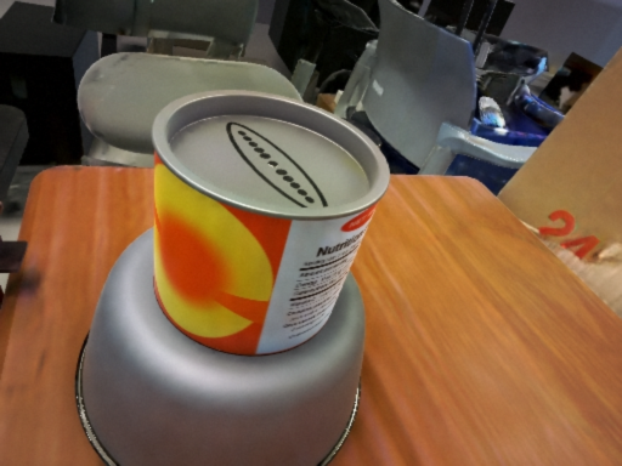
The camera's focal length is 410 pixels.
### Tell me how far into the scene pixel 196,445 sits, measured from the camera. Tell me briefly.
Measured from the camera, pixel 196,445 is 12.3 cm away.

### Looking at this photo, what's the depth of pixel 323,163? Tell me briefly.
In this image, the depth of pixel 323,163 is roughly 12.7 cm.

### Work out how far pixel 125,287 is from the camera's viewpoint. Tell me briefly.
The camera is separated from pixel 125,287 by 13.6 cm.

